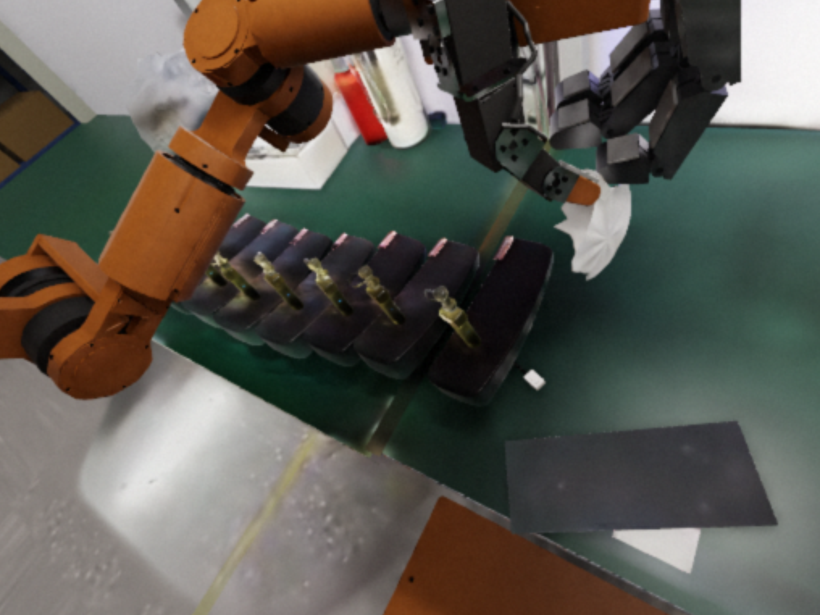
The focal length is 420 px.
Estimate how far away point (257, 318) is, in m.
0.515
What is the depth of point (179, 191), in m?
0.327
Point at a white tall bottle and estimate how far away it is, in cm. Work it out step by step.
Position in the image: (394, 100)
Edge pixels: (371, 105), (417, 87)
Apparent size = √((417 − 371)² + (105 − 87)²) = 49 px
Actual size ≈ 8.1 cm
Distance from the camera = focal length × actual size / apparent size = 420 × 8.1 / 49 = 69.4 cm
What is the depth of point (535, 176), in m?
0.260
